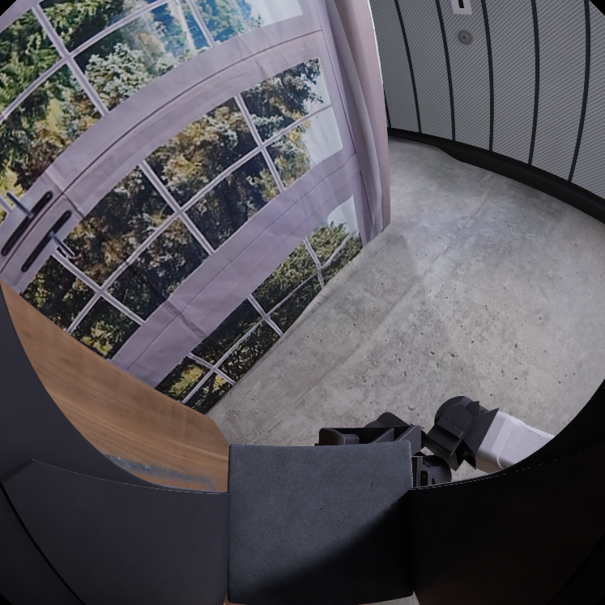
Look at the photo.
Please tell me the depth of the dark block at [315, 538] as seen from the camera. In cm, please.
6.0

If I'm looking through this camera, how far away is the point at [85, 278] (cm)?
38.4

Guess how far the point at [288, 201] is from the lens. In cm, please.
59.4

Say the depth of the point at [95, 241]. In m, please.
0.370

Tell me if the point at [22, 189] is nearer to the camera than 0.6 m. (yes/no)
yes

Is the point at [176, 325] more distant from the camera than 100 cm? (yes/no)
no

